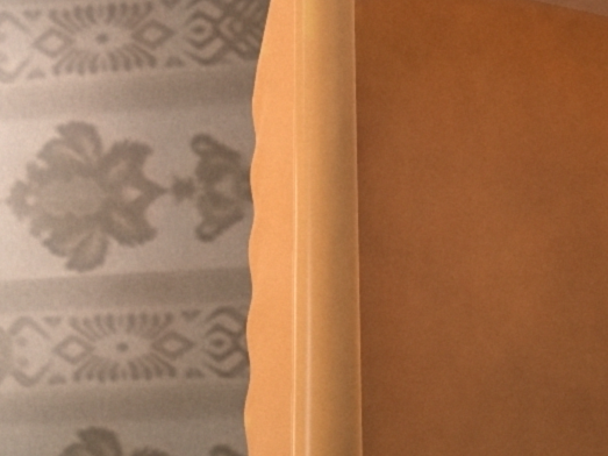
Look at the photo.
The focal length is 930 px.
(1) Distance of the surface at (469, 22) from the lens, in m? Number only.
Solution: 0.179
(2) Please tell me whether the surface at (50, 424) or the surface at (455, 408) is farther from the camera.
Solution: surface at (50, 424)
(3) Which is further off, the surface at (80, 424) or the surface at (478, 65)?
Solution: surface at (80, 424)
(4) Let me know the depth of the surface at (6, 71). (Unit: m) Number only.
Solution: 0.432
